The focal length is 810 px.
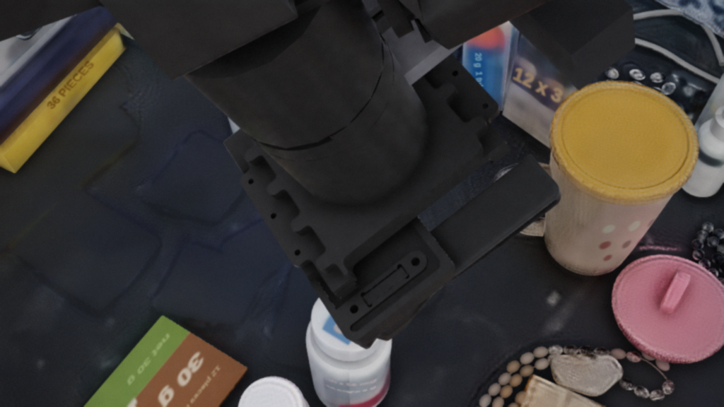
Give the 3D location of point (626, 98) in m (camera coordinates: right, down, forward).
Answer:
(0.158, -0.063, 0.483)

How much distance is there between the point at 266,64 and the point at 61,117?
0.478m

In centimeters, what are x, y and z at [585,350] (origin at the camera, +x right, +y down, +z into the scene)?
(14.5, 9.5, 52.5)

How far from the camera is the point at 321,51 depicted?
226 mm

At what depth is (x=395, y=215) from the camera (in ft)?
0.994

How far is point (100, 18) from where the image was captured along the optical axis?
64.8 centimetres

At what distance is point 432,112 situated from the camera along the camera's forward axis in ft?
1.027

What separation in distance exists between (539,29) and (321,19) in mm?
93

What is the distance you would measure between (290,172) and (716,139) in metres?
0.366

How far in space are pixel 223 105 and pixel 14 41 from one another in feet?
1.371

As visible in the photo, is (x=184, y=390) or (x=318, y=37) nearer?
(x=318, y=37)

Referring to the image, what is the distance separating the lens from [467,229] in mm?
316

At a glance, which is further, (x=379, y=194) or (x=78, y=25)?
(x=78, y=25)

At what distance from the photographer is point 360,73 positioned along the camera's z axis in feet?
0.810

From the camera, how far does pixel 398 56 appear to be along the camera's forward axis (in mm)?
290

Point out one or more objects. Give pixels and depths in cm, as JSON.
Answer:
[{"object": "off-white pendant", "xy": [594, 369], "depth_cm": 51.6}, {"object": "yellow box", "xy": [15, 150], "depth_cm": 61.1}, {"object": "pink round lid", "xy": [689, 330], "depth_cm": 51.3}]

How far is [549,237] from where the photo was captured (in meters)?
0.551

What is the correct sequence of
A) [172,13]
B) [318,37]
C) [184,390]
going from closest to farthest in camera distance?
1. [172,13]
2. [318,37]
3. [184,390]
